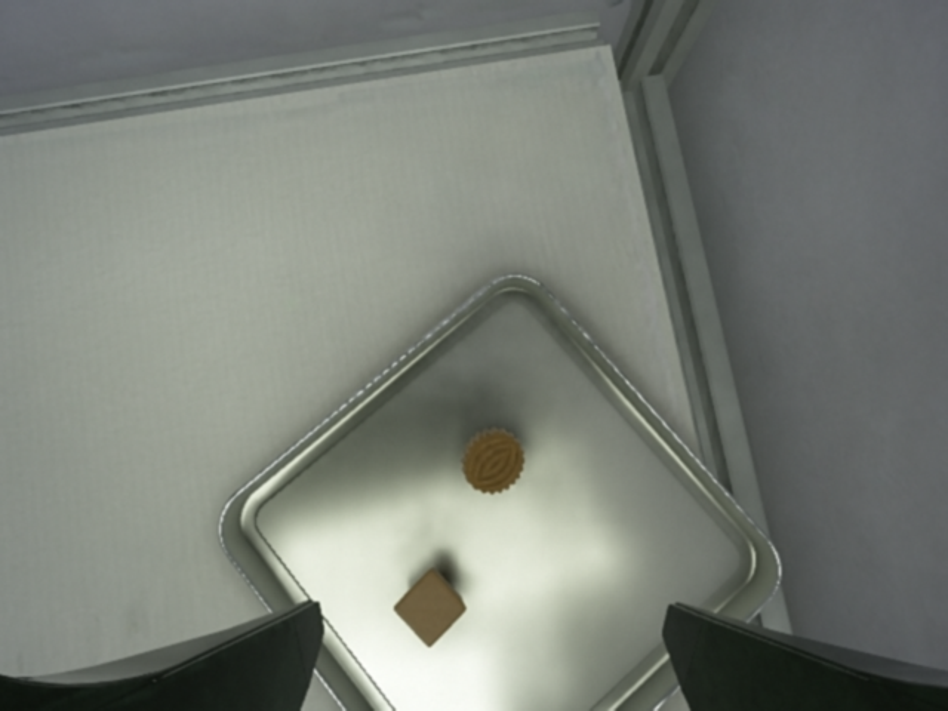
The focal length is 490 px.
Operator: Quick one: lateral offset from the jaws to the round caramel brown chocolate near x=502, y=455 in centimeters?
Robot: 0.8 centimetres to the right.
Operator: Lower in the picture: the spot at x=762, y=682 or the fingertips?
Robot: The spot at x=762, y=682.
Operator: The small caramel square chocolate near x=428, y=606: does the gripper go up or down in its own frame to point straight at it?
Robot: Down.
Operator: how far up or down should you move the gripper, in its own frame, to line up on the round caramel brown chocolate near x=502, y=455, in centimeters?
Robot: 1.7 centimetres down.
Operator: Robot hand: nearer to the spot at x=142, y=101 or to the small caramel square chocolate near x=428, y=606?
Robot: The small caramel square chocolate near x=428, y=606.
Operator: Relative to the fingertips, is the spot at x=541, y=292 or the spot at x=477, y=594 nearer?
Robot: The spot at x=477, y=594.
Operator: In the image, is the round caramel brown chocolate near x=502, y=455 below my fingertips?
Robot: No.
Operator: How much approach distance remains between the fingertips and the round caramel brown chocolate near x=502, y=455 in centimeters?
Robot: 8.2 centimetres.
